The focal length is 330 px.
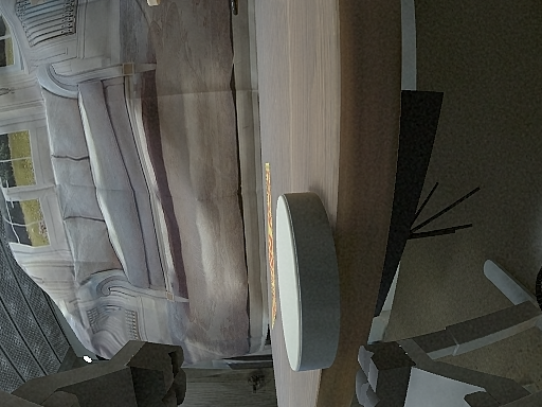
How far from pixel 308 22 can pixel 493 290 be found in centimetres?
130.3

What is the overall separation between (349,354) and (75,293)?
1.028 meters

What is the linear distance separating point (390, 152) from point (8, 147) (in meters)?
0.988

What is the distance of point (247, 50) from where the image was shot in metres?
0.662

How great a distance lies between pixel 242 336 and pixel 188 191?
0.506m

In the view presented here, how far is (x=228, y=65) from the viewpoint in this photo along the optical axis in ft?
2.165

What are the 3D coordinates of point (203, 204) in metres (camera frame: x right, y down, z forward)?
(-0.151, 0.002, 0.723)

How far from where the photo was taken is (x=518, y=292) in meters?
0.859

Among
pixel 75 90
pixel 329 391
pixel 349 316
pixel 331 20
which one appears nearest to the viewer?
pixel 331 20

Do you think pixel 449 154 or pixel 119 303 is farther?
pixel 449 154

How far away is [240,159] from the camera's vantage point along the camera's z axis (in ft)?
2.375

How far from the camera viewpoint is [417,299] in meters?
1.677

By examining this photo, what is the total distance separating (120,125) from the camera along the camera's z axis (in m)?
0.650

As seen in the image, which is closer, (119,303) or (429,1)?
(119,303)

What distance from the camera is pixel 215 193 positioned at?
0.721 metres

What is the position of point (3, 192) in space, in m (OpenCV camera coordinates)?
(-0.786, -0.021, 0.734)

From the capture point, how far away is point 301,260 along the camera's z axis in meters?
0.116
